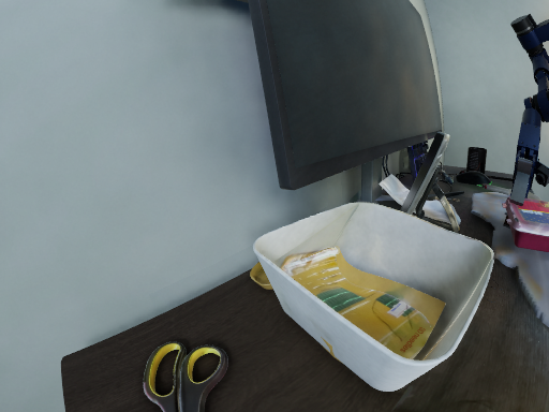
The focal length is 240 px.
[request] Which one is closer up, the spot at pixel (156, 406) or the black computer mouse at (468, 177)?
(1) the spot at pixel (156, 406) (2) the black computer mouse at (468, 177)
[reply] 1
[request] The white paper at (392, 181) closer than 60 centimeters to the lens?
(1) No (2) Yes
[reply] 2
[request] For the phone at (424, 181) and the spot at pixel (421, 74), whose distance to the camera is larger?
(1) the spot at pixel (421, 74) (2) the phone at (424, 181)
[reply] 1
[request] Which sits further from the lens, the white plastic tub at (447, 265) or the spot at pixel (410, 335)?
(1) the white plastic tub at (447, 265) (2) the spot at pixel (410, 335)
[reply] 1
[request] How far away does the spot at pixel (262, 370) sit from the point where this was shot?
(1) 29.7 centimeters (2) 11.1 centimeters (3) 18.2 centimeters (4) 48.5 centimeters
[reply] 3
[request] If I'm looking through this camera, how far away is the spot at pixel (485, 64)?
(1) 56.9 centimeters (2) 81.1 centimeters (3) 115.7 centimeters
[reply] 3
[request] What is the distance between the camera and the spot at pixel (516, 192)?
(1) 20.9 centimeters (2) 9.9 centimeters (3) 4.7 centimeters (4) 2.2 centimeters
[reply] 1
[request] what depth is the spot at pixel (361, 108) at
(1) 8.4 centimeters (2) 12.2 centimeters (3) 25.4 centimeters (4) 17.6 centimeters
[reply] 3
